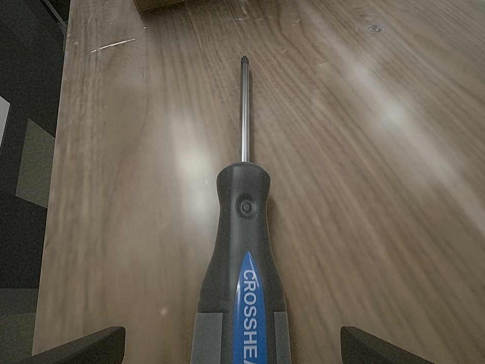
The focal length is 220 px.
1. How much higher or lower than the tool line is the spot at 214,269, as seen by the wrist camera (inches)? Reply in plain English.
Should be 0.8 in up.
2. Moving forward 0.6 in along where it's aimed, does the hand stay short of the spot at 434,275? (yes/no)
Yes
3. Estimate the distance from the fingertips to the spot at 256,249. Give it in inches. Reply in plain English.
Approximately 1.2 in.
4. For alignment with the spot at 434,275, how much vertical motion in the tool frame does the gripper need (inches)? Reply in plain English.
It's 0.5 in up.
